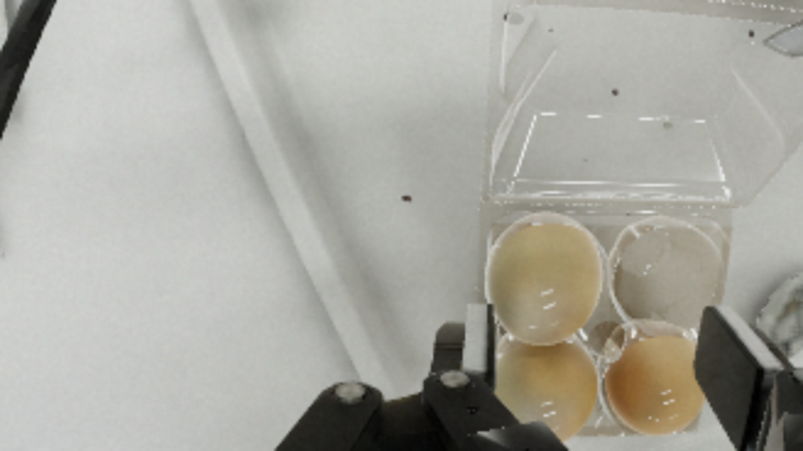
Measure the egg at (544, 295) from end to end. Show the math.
True size: about 4.5 cm
Opposite edges: (544, 223), (544, 344)
Size in the image = 344 - 223 = 121 px
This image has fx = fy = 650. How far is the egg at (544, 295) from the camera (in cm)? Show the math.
Depth = focal length * true size / size in the image = 650 * 4.5 / 121 = 24.2 cm
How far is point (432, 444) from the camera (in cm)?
11.3
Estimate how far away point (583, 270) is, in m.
0.231
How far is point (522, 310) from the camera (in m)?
0.224
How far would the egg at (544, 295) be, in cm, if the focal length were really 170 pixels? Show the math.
Depth = focal length * true size / size in the image = 170 * 4.5 / 121 = 6.3 cm
